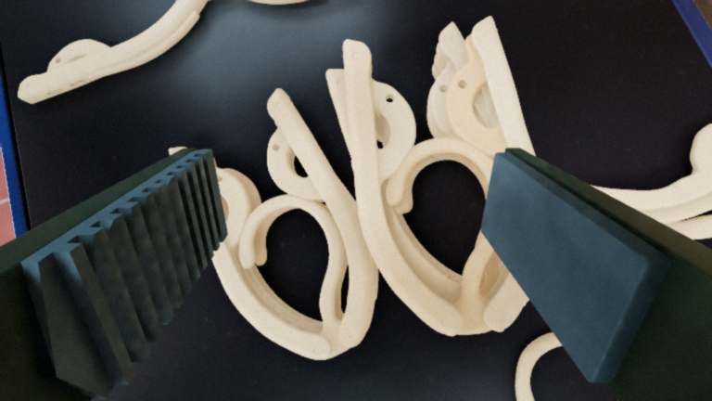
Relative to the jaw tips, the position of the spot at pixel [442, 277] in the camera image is lower.
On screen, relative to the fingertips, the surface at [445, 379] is lower.
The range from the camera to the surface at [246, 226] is 158 millimetres.
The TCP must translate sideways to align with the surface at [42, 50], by 198 millimetres left.
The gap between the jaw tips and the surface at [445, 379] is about 122 millimetres.
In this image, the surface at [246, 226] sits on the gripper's left.
